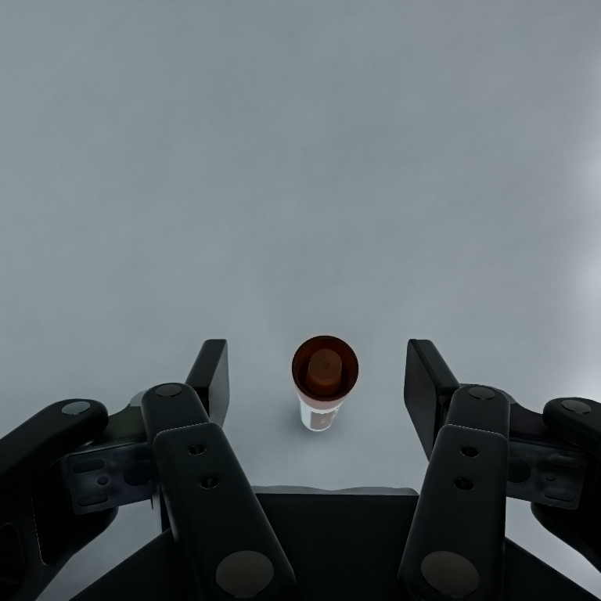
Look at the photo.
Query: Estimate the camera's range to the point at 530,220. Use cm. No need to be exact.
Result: Somewhere near 30 cm.
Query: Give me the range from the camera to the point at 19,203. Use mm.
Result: It's 310 mm away.
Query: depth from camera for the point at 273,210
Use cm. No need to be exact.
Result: It's 31 cm away.
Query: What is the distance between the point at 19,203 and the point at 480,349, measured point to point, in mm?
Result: The distance is about 278 mm.
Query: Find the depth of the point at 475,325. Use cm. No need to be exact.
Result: The camera is 28 cm from the point at 475,325.
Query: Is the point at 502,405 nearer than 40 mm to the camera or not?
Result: No
